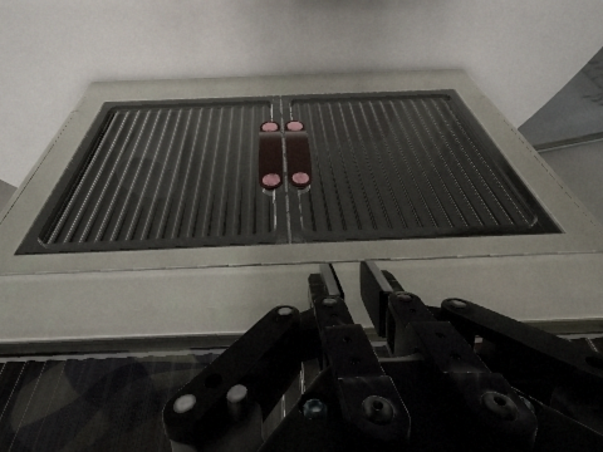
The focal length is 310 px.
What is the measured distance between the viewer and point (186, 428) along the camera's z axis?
71 mm

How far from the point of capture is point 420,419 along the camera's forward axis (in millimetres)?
75

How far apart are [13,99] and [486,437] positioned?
0.536 meters

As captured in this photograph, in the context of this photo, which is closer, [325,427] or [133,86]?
[325,427]

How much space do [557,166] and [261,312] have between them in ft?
2.520

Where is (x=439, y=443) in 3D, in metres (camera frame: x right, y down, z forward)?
(0.029, 0.047, 0.069)

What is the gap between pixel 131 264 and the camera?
20.3 cm

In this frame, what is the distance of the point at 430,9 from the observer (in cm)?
34.0

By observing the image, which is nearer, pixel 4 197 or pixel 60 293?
pixel 60 293

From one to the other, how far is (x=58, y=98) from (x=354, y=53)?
1.209ft

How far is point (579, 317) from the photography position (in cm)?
19.7

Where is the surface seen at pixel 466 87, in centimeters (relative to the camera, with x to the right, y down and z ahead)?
(18.4, -15.7, 36.6)

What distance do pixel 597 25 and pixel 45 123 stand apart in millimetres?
677

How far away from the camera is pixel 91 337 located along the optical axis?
17.3cm

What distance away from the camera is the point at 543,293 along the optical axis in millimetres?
206

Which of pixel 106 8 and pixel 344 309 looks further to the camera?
pixel 106 8

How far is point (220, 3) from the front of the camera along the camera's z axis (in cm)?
31.2
